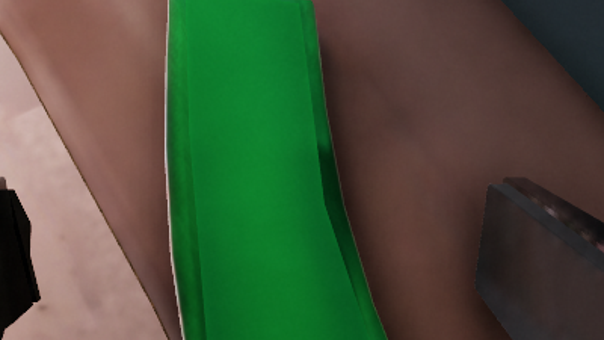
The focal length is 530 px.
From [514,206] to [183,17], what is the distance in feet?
0.219

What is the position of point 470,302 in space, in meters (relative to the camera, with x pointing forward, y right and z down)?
(0.094, 0.031, 0.024)

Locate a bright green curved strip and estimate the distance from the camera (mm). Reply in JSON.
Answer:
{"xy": [308, 318], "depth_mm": 78}

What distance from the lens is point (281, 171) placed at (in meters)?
0.087

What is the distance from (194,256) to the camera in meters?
0.081

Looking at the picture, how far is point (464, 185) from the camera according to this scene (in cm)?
10.4

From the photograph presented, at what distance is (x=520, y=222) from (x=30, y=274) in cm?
7.4

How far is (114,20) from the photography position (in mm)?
115

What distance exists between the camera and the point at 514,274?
0.074 metres

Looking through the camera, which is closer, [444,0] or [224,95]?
[224,95]

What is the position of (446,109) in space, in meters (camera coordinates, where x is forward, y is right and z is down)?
(0.110, 0.030, -0.013)

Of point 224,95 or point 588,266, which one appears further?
point 224,95

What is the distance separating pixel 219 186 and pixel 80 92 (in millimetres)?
43

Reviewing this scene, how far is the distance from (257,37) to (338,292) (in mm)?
49

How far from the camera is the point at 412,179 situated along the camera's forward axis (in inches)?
4.08

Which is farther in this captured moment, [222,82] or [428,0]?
[428,0]

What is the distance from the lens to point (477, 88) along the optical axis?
0.113 meters

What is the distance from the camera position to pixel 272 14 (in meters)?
0.100
